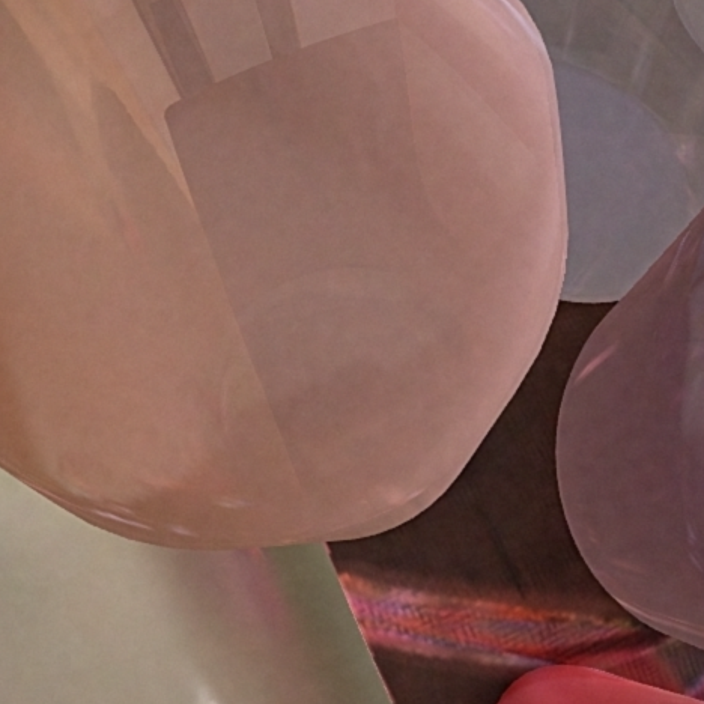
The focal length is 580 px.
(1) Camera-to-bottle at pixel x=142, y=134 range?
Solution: It's about 28 millimeters away.
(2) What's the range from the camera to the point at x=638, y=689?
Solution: Maybe 97 millimeters.
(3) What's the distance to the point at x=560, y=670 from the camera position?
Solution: About 135 millimeters.
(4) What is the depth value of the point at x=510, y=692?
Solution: Close to 138 millimeters.
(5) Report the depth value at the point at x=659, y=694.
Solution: I'd estimate 91 millimeters.
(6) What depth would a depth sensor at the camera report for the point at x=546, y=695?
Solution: About 115 millimeters.
